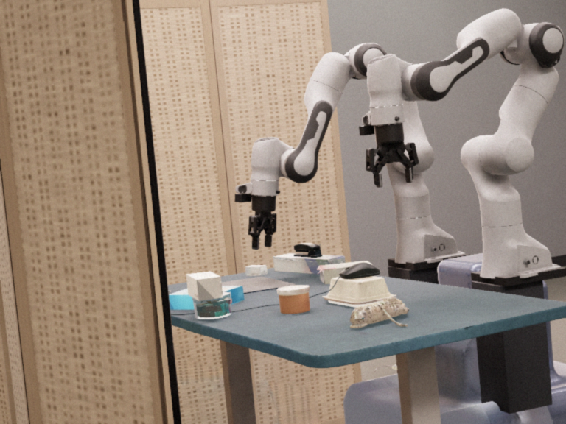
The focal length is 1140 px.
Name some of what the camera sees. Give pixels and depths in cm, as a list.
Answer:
- white box (207, 281): 293.6 cm
- beige container (373, 288): 295.7 cm
- black mouse (350, 272): 300.3 cm

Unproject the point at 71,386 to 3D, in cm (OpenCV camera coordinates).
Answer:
(-42.3, 34.9, 227.7)

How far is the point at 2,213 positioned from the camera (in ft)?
8.374

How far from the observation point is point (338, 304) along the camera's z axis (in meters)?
3.018

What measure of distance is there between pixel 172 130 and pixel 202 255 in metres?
0.466

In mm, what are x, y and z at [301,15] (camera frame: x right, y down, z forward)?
(68, -743, 4301)

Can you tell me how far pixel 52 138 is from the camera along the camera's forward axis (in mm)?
2212

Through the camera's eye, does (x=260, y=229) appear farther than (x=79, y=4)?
Yes

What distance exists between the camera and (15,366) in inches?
105.88

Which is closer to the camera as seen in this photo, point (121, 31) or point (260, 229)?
point (121, 31)

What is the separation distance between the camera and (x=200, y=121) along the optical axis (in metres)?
4.125

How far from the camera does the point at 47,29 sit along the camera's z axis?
85.74 inches

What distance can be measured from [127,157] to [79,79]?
0.196 meters

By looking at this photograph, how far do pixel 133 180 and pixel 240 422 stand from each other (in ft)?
5.854

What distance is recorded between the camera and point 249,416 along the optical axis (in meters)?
3.650

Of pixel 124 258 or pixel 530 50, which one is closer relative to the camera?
pixel 124 258

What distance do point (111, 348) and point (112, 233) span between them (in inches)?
8.78

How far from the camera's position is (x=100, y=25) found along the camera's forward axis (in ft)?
6.718
